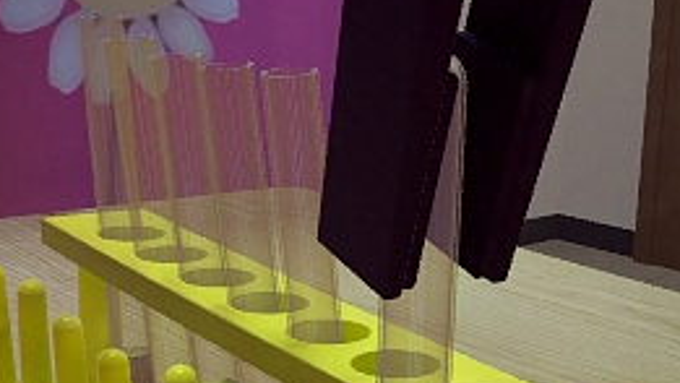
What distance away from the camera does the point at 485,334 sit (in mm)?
648

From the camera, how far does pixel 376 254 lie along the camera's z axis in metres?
0.23

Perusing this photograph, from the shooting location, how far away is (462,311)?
68.9 cm

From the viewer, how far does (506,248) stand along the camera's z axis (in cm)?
24.3

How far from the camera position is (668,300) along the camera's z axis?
0.72m

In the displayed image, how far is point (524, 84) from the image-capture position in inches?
8.98

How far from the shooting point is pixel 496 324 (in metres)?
0.67

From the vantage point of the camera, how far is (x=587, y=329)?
2.166ft
